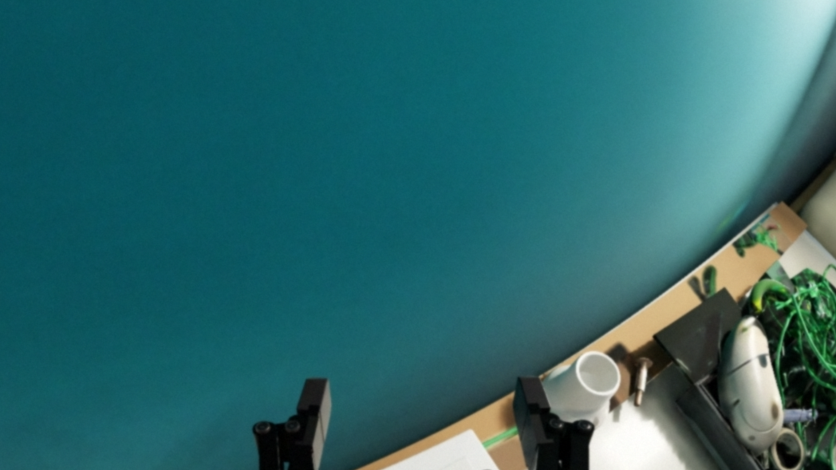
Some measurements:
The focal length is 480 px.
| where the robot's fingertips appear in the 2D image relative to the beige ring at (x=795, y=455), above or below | Above. |
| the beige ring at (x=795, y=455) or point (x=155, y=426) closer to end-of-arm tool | Point (x=155, y=426). |
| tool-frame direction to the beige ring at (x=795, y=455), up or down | Down. |
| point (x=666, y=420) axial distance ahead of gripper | 5.6 in. |
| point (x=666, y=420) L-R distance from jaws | 9.2 in right. |
